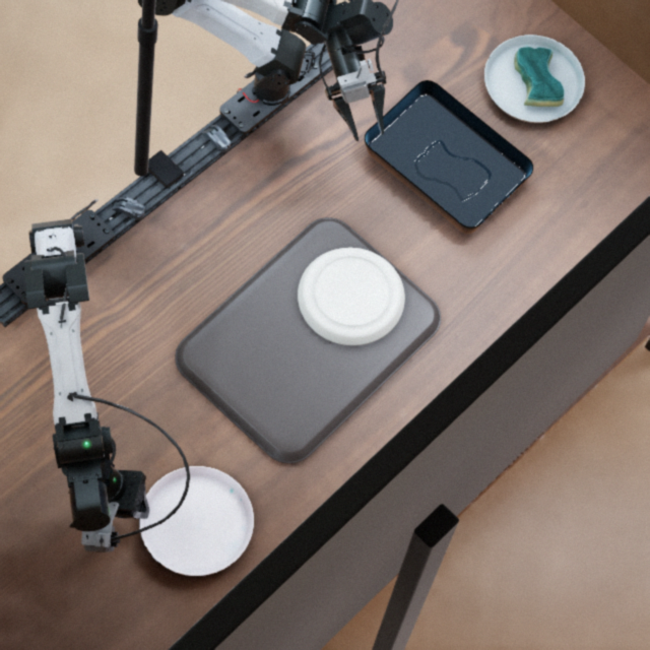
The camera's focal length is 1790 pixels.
The small black tray at (440,156) has a depth from the camera of 10.6 feet.
In camera coordinates, the white plate at (348,311) has a depth of 10.1 feet.
In the depth comparison of the surface at (61,265) and the surface at (446,283), the closer one is the surface at (61,265).
From the large dark grey tray at (288,362) to the small black tray at (440,156) it is 1.6 feet.
